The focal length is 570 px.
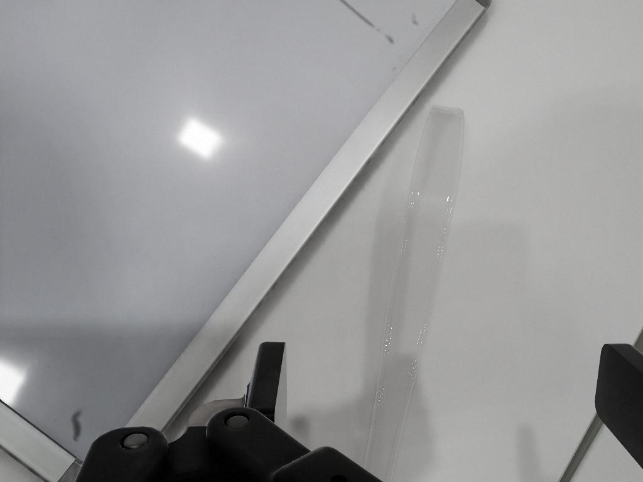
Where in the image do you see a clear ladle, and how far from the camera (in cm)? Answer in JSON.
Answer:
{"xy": [393, 382], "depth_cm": 23.1}

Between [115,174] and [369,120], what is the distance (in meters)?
0.105

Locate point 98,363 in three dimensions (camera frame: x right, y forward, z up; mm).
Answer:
(-85, 218, -47)

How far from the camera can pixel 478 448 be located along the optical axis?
0.248 metres

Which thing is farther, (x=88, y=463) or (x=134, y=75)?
(x=134, y=75)

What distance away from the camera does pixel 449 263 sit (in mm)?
255

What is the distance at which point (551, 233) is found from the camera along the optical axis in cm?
26.2

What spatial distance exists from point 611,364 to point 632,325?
0.431 ft

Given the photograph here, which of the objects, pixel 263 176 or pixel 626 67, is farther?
pixel 626 67

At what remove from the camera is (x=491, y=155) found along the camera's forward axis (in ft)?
0.860

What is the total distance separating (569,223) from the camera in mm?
264

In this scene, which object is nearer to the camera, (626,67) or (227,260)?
(227,260)

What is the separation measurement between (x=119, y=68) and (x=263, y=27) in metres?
0.061

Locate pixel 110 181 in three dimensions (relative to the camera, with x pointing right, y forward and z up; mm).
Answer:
(-84, 226, 24)

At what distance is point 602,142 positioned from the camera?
27.0cm

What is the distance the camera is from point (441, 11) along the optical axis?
0.822 feet

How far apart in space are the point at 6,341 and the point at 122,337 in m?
0.042

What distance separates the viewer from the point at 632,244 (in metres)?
0.267
